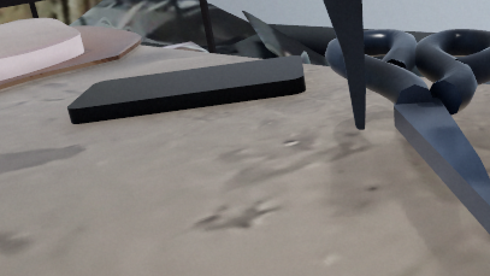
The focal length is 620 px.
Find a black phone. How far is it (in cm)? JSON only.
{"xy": [228, 90], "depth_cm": 42.5}
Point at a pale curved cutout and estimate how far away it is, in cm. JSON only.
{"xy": [51, 41], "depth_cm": 63.6}
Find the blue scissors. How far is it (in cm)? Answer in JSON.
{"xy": [483, 53], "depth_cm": 27.7}
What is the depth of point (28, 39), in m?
0.655
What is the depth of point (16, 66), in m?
0.583
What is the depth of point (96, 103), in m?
0.428
